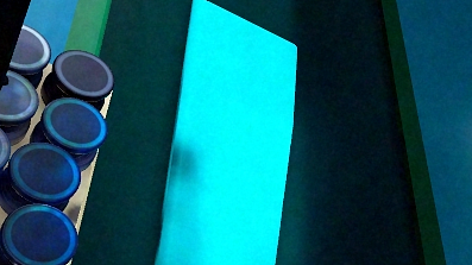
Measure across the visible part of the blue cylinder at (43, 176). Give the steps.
Physical size ~ 6.7 cm
Opposite edges: (0, 180), (80, 174)
Apparent size = sqrt((80 - 0)**2 + (180 - 174)**2) = 80 px
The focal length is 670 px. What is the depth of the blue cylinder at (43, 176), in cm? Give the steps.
Distance from the camera = focal length * physical size / apparent size = 670 * 6.7 / 80 = 56.1 cm
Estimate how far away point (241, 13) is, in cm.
113.7
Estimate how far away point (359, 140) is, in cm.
112.5
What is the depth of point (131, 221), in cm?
78.7
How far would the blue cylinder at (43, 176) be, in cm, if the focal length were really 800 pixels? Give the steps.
Distance from the camera = focal length * physical size / apparent size = 800 * 6.7 / 80 = 67.0 cm
